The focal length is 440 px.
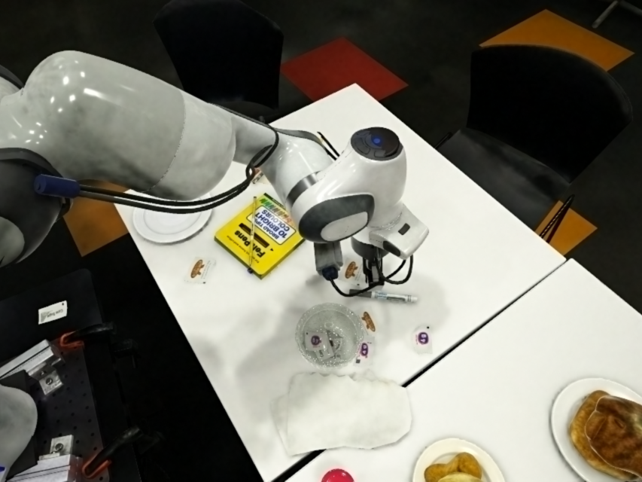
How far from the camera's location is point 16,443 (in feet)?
2.270

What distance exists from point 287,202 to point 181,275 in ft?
1.487

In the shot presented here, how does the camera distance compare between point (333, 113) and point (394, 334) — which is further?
point (333, 113)

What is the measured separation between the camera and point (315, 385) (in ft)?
2.657

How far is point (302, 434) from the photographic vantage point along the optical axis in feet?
2.516

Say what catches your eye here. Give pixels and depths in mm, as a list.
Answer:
- yellow marker box (278,244): 981 mm
- white paper napkin (336,408): 793 mm
- white plate (442,450): 746 mm
- small packet (421,334): 866 mm

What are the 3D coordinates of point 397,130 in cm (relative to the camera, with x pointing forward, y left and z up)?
(119.9, -20.5, 29.8)

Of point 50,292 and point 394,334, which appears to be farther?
point 50,292

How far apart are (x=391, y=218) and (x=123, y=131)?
1.323 ft

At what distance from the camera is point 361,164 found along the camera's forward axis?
0.570 meters

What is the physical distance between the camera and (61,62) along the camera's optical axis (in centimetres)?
34.9

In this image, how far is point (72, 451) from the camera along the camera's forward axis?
0.750 meters

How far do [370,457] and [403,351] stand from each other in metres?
0.200

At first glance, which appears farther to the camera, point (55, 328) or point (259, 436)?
point (55, 328)

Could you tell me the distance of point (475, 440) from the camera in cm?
76.3

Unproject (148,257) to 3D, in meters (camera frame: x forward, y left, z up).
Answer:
(0.993, 0.388, -0.038)

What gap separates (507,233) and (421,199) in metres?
0.206

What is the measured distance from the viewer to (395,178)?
1.949 feet
